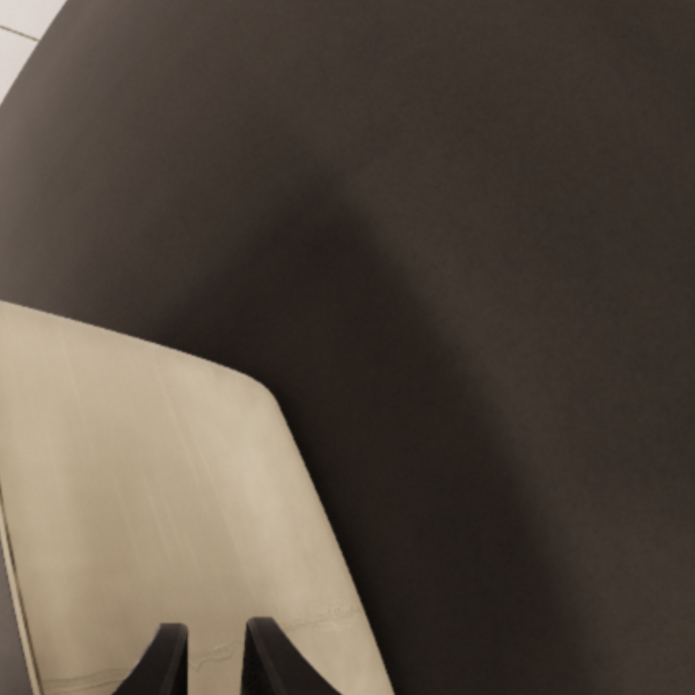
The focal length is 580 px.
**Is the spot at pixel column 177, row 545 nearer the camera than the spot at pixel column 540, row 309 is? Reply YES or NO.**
YES

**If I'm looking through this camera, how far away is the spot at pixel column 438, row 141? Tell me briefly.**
Close to 29.6 cm.

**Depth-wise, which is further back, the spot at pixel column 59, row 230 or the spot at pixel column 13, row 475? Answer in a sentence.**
I'd go with the spot at pixel column 59, row 230.

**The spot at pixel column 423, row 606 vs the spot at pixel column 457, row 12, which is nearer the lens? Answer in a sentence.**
It looks like the spot at pixel column 423, row 606 is nearer.

